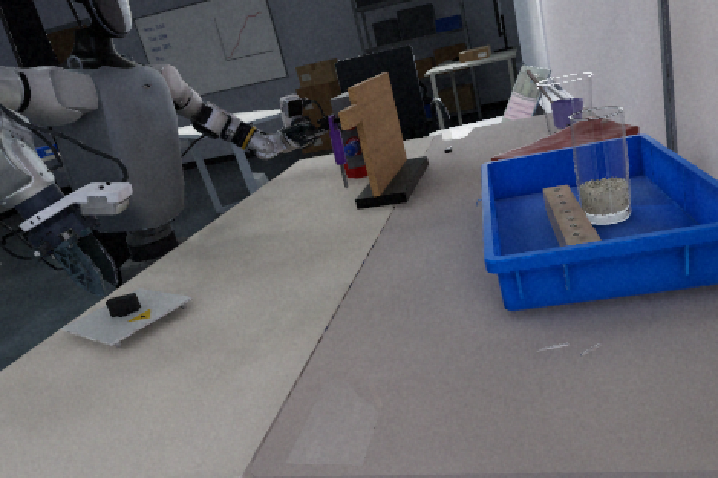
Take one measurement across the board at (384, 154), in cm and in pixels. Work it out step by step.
Physical size ≈ 22.0 cm
Edges: (365, 81), (397, 203)
Apparent size = sqrt((397 - 365)^2 + (203 - 81)^2) = 126 px
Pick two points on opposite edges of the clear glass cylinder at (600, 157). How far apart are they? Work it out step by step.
Physical size ≈ 14.2 cm
Edges: (595, 107), (607, 223)
Apparent size = sqrt((607 - 595)^2 + (223 - 107)^2) = 117 px
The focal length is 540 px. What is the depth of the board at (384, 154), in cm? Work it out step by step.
Distance from the camera = focal length * physical size / apparent size = 540 * 22.0 / 126 = 94.3 cm
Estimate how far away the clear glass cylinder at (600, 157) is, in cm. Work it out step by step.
Distance from the camera = focal length * physical size / apparent size = 540 * 14.2 / 117 = 65.5 cm
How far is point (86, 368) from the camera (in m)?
0.59
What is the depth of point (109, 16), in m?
0.90
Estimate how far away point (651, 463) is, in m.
0.32
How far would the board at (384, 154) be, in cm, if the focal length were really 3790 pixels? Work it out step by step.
Distance from the camera = focal length * physical size / apparent size = 3790 * 22.0 / 126 = 661.7 cm
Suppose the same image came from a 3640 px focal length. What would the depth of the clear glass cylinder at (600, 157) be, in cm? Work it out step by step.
Distance from the camera = focal length * physical size / apparent size = 3640 * 14.2 / 117 = 441.8 cm
